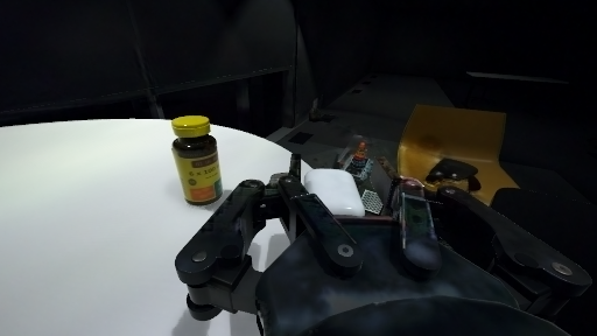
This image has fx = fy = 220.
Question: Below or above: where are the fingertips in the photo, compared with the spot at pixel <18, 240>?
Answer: above

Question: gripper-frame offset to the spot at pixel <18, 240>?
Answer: left by 313 millimetres, then down by 92 millimetres, then forward by 9 millimetres

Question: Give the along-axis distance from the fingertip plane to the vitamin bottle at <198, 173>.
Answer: 74 millimetres

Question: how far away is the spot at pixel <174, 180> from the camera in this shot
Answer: 337 millimetres

